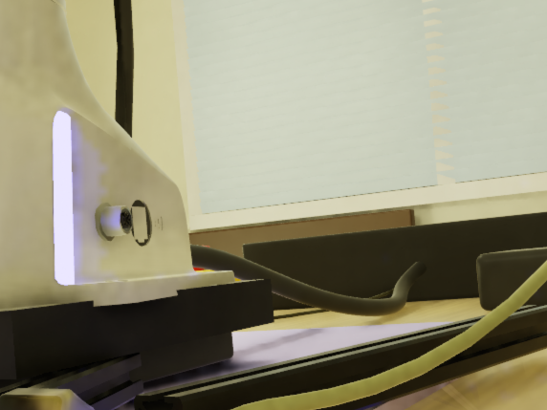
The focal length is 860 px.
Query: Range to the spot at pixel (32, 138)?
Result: around 36.2 centimetres
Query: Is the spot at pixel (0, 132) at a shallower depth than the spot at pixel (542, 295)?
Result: yep
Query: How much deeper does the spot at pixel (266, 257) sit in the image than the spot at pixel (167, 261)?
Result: around 65.2 centimetres
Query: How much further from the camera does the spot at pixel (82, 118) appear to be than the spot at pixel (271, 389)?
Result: around 12.9 centimetres
